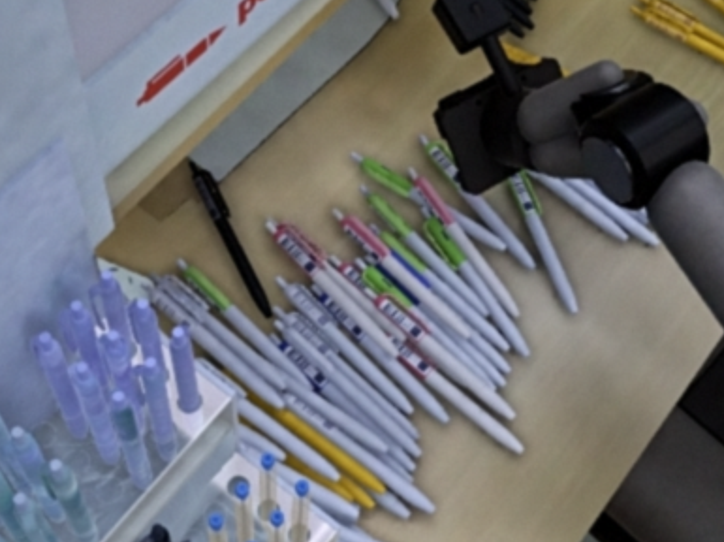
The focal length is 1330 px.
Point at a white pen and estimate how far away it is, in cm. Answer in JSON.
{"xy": [442, 217], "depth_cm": 103.4}
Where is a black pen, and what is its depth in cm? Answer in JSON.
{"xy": [521, 2], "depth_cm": 116.0}
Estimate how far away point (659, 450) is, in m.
1.544
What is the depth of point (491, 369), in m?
0.984
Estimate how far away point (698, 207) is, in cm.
78.2
